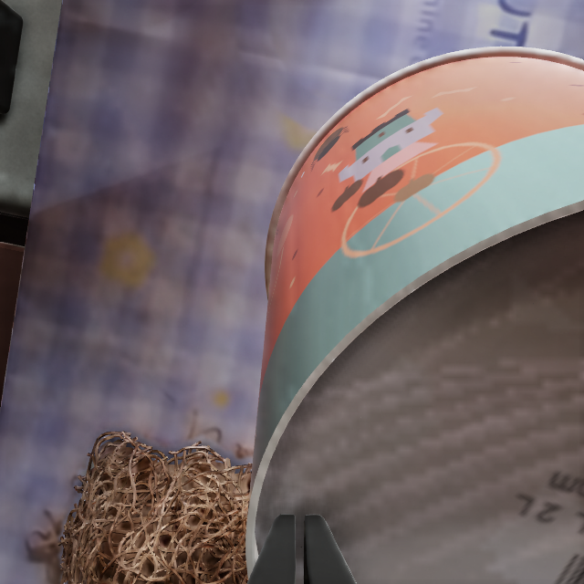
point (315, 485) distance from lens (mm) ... 95
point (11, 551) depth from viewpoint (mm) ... 374
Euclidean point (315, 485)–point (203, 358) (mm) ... 274
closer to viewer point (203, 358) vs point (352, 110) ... point (352, 110)
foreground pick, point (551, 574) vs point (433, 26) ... point (551, 574)
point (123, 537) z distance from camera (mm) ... 319
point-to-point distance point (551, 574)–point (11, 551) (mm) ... 394
